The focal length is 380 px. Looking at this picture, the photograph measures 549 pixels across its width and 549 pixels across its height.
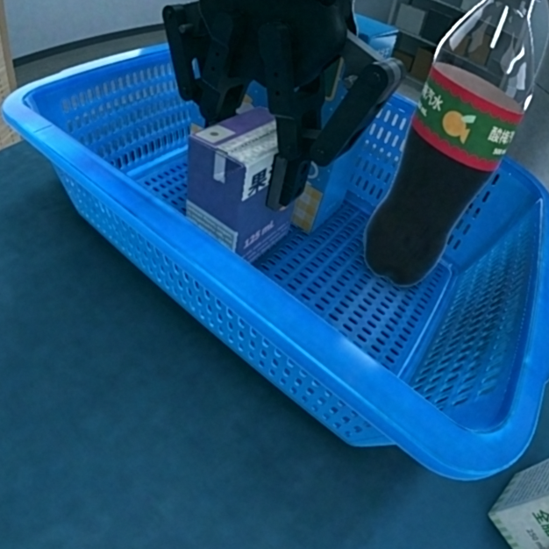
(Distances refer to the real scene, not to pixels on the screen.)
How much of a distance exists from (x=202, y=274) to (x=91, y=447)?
12.5 cm

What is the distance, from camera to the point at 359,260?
0.297 metres

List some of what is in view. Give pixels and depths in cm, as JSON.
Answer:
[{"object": "cola bottle", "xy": [474, 131], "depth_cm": 17.9}, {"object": "blue basket", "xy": [332, 361], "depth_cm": 11.4}]

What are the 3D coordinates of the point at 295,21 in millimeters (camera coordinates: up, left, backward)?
(107, -13, -136)

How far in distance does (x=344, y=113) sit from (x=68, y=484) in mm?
223

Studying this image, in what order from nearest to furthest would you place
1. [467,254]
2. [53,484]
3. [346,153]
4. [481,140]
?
[53,484]
[481,140]
[346,153]
[467,254]

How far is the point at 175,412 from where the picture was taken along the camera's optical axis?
19.6cm

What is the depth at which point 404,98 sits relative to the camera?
29.2 centimetres

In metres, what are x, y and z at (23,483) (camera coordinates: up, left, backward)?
(-0.113, 0.126, -0.145)

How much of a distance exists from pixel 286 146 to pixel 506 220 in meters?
0.207

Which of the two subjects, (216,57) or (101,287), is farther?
(101,287)

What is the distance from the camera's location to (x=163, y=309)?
237mm

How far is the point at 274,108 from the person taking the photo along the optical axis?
0.539 ft

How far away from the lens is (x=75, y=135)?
246 mm

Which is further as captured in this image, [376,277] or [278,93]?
[376,277]

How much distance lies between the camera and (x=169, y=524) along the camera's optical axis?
155mm

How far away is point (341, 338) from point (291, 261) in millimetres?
163

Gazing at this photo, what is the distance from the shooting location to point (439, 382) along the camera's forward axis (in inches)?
7.39
